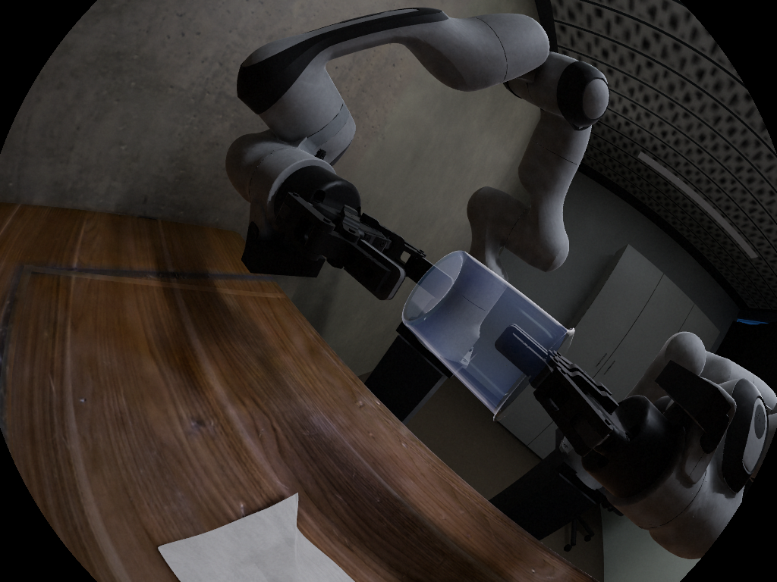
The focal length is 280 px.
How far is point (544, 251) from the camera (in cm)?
51.0
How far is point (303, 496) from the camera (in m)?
0.21
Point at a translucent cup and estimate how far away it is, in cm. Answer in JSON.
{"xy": [514, 329], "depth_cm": 14.4}
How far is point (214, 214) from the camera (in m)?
0.57
